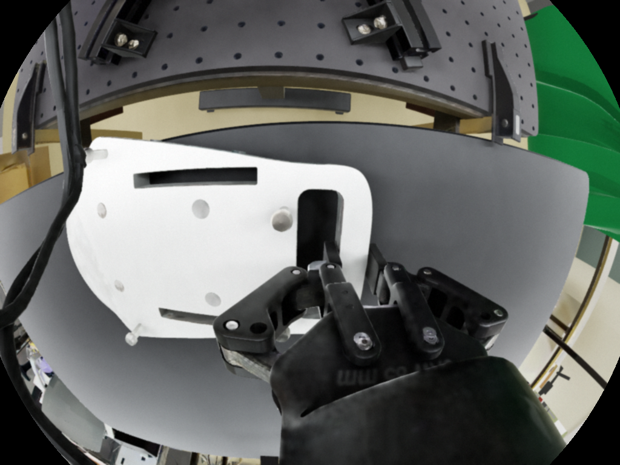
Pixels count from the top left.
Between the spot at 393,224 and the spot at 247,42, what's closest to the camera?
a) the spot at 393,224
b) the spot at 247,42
b)
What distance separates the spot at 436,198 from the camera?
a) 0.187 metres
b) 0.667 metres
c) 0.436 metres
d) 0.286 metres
a)
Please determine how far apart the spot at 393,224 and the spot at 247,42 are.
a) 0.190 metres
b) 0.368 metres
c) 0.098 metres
a)
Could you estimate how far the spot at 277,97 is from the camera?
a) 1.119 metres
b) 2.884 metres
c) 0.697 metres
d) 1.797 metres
c)
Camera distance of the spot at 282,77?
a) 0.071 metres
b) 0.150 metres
b)
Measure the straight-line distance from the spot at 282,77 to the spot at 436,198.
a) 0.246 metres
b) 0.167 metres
b)
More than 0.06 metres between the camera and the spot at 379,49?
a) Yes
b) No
a)
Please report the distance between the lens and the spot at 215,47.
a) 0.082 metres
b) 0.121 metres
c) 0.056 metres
b)
